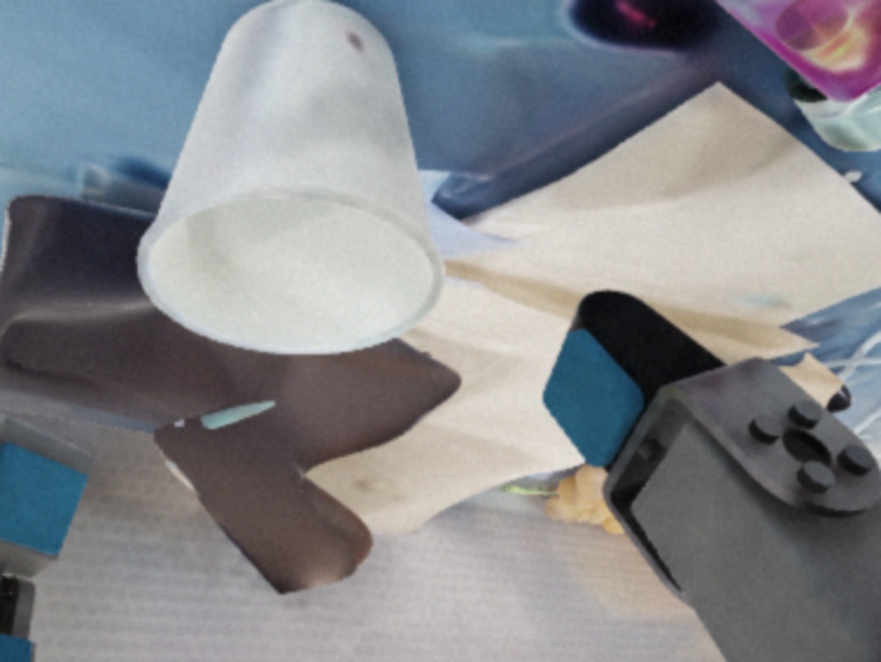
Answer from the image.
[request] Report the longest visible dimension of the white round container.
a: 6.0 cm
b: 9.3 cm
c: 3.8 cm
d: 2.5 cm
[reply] b
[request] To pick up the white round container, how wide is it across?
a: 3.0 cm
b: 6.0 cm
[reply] b
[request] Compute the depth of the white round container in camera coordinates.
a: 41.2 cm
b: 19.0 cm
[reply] b
